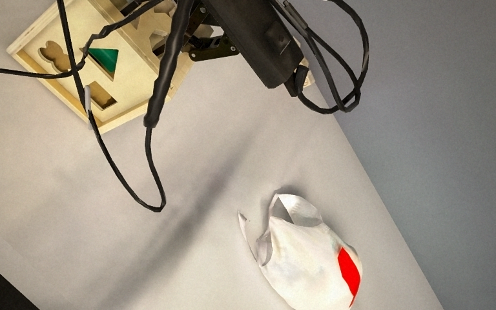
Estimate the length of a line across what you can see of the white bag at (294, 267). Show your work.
True span ≈ 15.0 cm
Edge pixels: (273, 288), (333, 231)
Apparent span = sqrt((333 - 273)^2 + (288 - 231)^2) = 83 px
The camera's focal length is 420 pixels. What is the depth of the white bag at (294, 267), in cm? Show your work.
Distance = focal length * true span / apparent span = 420 * 15.0 / 83 = 75.9 cm
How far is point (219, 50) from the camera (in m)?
0.425
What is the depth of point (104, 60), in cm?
53.1
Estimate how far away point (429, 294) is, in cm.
129.7
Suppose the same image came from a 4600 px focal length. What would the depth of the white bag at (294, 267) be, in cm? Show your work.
Distance = focal length * true span / apparent span = 4600 * 15.0 / 83 = 831.3 cm
